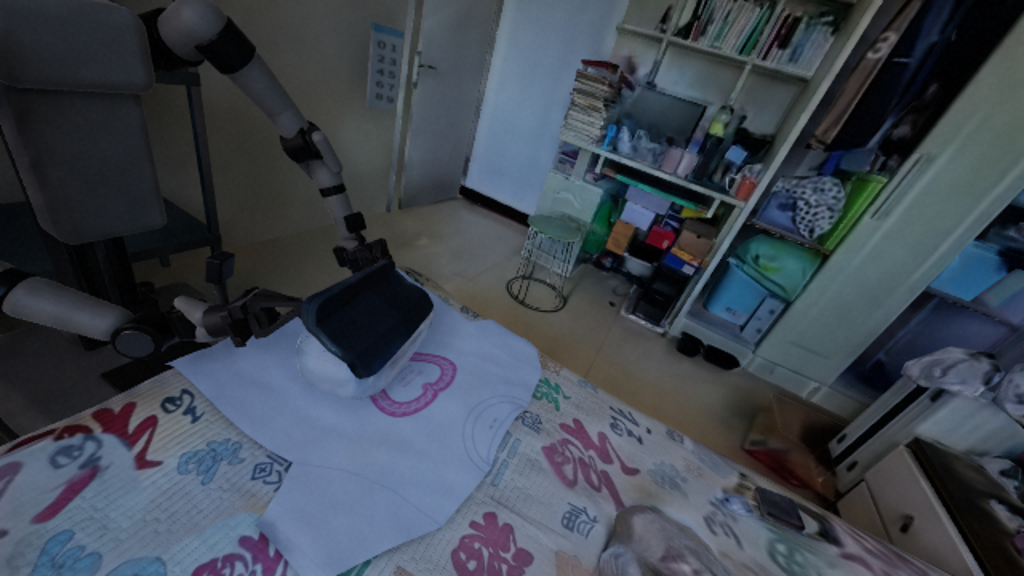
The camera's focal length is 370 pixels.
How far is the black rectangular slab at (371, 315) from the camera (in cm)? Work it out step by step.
Real size ≈ 16.3 cm
Edges: (336, 283), (403, 345)
Apparent size = √((403 − 336)² + (345 − 283)²) = 91 px
Depth = focal length × real size ÷ apparent size = 370 × 16.3 ÷ 91 = 66.3 cm
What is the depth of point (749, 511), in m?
0.77
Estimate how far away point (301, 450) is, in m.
0.62
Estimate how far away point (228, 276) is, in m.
0.59
